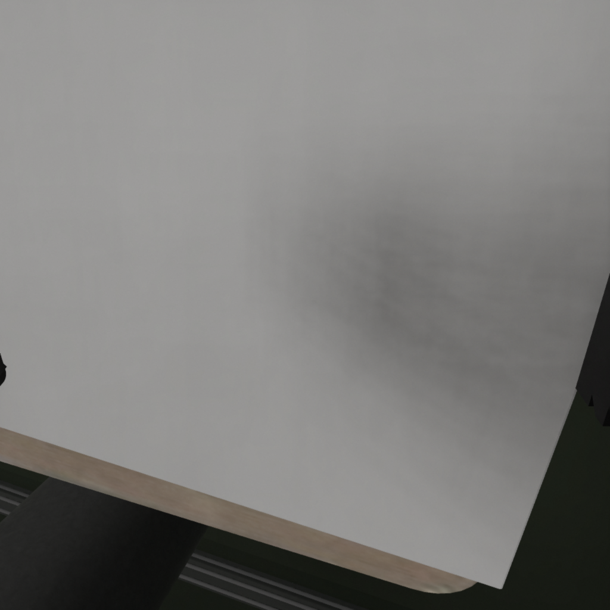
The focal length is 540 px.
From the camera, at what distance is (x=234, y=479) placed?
17.7 centimetres

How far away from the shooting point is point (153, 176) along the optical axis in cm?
14.4

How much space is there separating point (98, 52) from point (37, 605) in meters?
0.442

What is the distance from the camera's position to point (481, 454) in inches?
5.80

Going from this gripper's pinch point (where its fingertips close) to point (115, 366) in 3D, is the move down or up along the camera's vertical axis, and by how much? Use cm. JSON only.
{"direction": "down", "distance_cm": 1.9}

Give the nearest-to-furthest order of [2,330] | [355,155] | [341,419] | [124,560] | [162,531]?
[355,155]
[341,419]
[2,330]
[124,560]
[162,531]

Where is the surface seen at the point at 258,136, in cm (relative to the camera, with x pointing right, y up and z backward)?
(-1.1, 4.1, -13.2)

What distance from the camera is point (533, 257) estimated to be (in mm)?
124

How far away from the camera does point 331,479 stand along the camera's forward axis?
0.544 ft

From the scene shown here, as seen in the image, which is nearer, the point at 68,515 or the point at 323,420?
the point at 323,420

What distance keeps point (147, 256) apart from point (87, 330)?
37 millimetres

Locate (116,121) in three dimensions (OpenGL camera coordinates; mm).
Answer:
(-50, 48, -141)

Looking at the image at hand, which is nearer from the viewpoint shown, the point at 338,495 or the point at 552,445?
the point at 552,445

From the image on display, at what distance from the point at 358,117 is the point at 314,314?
0.052m

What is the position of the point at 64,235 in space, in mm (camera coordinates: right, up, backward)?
(-72, 21, -160)

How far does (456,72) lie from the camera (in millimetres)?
114

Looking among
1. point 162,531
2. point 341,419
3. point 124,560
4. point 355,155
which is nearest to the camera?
point 355,155

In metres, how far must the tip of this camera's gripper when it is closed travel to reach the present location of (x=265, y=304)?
0.079

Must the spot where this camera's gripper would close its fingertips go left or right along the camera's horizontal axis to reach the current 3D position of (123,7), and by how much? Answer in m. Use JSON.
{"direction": "left", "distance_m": 0.043}

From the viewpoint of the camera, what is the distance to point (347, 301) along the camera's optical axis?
142 millimetres

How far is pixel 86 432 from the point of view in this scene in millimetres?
189

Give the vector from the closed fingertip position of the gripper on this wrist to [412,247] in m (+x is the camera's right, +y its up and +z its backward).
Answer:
(0.027, 0.015, -0.060)

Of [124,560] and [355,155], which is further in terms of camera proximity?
[124,560]

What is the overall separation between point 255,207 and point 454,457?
88mm

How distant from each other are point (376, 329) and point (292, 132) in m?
0.054

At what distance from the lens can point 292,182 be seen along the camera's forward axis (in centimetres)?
13.4

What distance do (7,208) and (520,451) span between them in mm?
164
